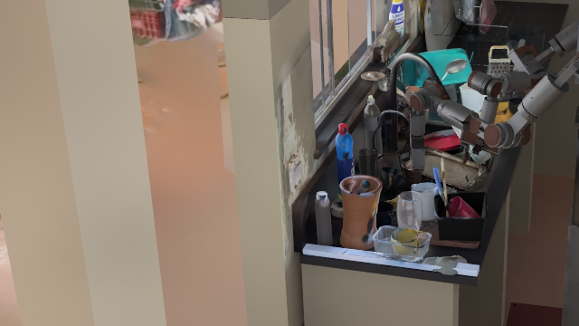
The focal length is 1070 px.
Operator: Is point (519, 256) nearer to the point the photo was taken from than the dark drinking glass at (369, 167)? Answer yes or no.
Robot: No.
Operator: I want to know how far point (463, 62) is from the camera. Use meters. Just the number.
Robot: 4.26
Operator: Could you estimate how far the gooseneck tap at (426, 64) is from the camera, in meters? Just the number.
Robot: 3.83
